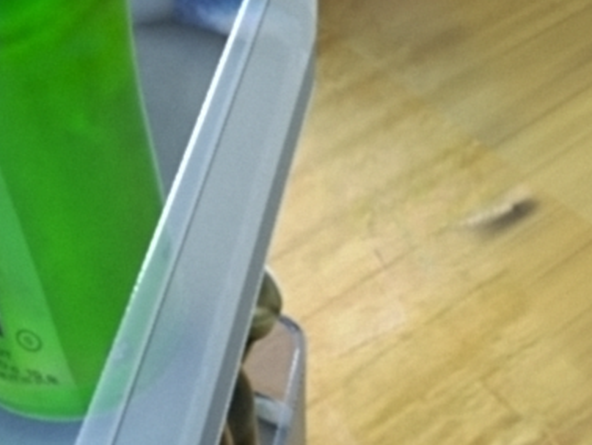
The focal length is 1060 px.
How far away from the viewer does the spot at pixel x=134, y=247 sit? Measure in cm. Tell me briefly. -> About 25.3 centimeters from the camera.
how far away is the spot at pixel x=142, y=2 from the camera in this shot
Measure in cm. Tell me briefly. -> Somewhere near 41.3 centimeters.
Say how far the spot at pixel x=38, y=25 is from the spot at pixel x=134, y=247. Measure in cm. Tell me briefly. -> ~7.4 centimeters
